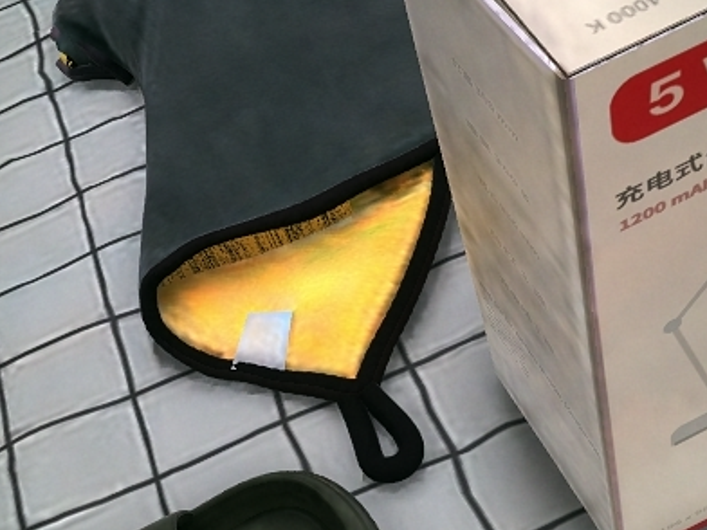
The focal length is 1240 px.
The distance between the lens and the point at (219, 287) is 455 millimetres.
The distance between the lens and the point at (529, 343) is 342 millimetres.
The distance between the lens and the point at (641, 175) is 241 millimetres.
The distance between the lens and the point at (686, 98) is 231 millimetres.
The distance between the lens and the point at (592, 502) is 358 millimetres.
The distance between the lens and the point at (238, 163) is 475 millimetres.
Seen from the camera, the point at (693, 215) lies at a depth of 257 millimetres.
